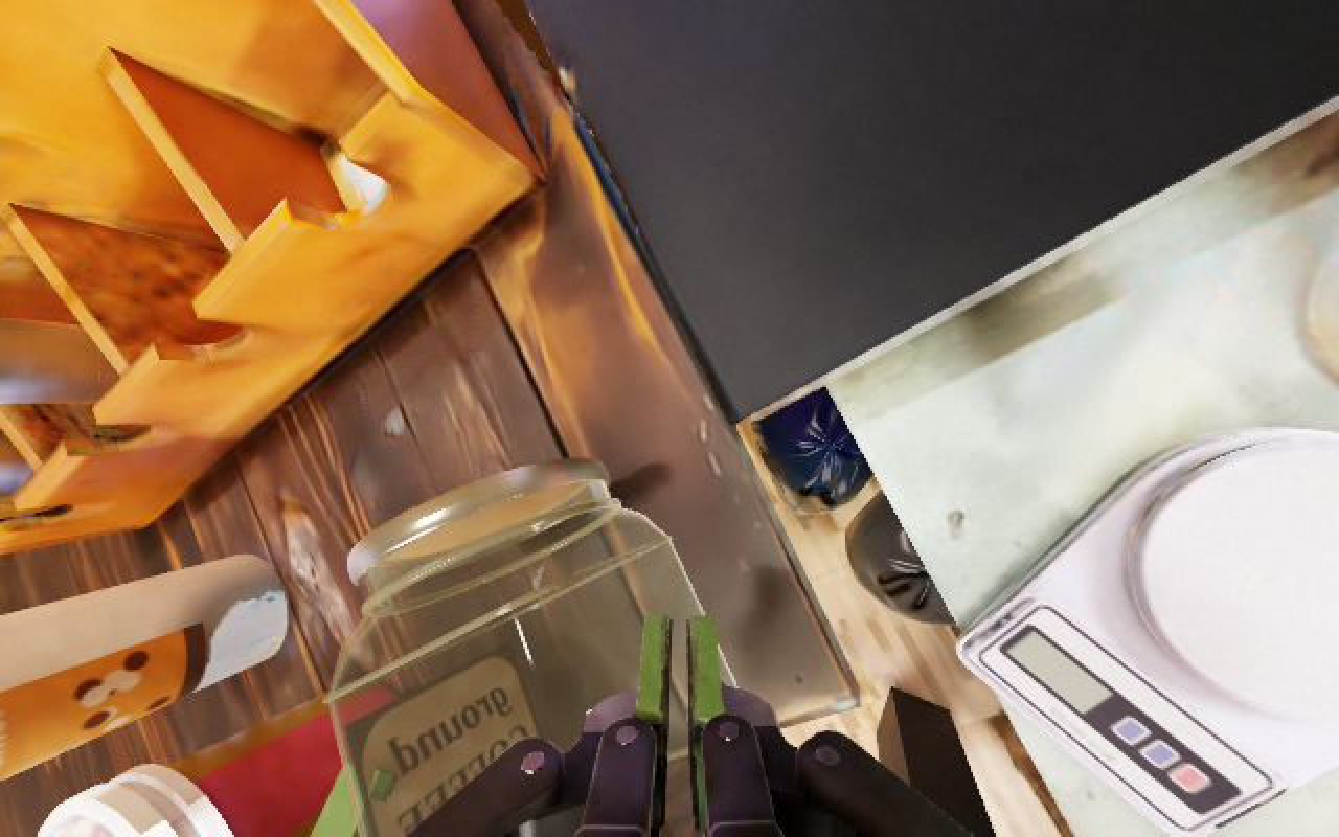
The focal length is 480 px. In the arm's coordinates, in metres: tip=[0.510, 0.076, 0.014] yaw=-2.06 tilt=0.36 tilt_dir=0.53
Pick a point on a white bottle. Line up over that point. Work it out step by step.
White bottle: at (93, 685)
Where the gripper would land: (740, 553)
Gap right in the image ≈ -0.330 m
Gap up in the image ≈ -0.060 m
Image right, in the arm's axes = (cos(yaw), sin(yaw)) = (cos(-2.06), sin(-2.06)) = (-0.470, -0.883)
Image up, in the arm's axes = (-sin(yaw), cos(yaw)) = (0.883, -0.470)
Move = gap right × image right + gap up × image up = -0.330 × (-0.470, -0.883) + (-0.060) × (0.883, -0.470) = (0.102, 0.320) m
New position = tip + move = (0.510, 0.076) + (0.102, 0.320) = (0.612, 0.396) m
Distance to move = √(0.102² + 0.320²) = 0.336 m
Lined up already (within 0.02 m)? 0.336 ≥ 0.02, so no
